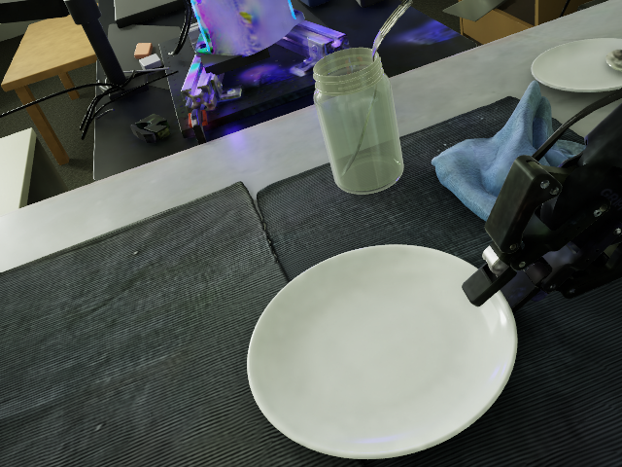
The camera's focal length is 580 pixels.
**Question:** How far from the camera would you say the large white plate at x=403, y=336 is (metres)?
**Answer:** Approximately 0.438 meters.

**Question:** Is the camera more than 0.95 meters away from the glass jar at x=359, y=92? Answer yes or no.
**Answer:** No.

**Question:** At what distance from the camera does the fork at x=383, y=33 appear (metres)?
**Answer:** Approximately 0.527 meters.

**Question:** Distance to the surface at x=487, y=109 exceeds distance to the surface at x=101, y=375 by how much (metres)?
**Answer:** Approximately 0.187 meters.

**Question:** depth of the surface at x=418, y=121
Give it in metres.
**Answer:** Approximately 0.699 meters.

